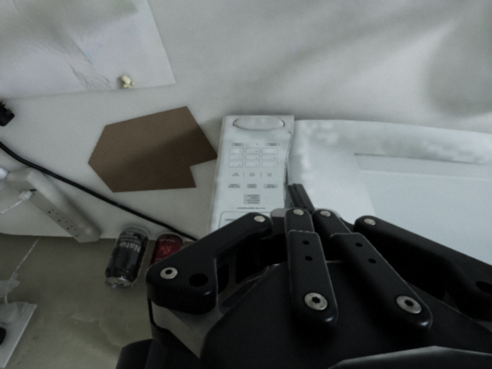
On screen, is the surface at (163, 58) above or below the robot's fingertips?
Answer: above
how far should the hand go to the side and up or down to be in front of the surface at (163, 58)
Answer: 12.9cm to the left; 8.5cm up
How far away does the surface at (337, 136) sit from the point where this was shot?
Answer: 34.9cm
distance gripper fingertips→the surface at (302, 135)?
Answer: 19.7cm
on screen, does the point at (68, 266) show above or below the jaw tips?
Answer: below
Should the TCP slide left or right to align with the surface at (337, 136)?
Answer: right
